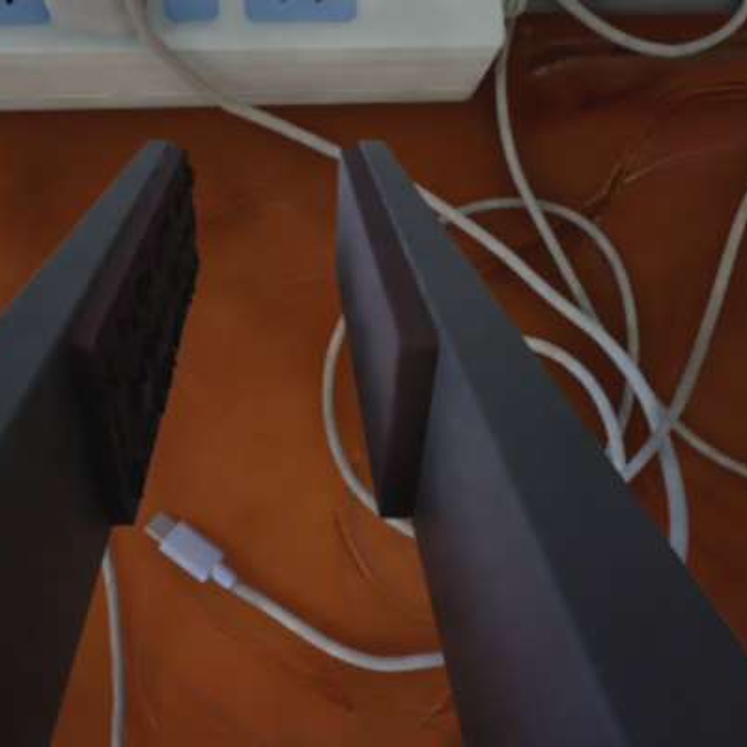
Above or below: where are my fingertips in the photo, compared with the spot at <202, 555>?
The fingertips appear above the spot at <202, 555> in the photo.
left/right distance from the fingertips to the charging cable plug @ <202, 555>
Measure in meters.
Estimate: 0.025 m to the left.
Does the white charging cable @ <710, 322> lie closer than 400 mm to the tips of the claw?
Yep.
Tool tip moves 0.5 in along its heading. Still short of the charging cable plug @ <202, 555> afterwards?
Yep.
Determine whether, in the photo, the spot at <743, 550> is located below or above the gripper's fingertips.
In the photo, the spot at <743, 550> is below the gripper's fingertips.
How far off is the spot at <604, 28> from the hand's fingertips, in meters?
It's 0.166 m.
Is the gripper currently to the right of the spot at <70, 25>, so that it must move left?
Yep.
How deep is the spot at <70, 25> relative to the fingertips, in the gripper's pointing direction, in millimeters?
That'd be 113 mm.
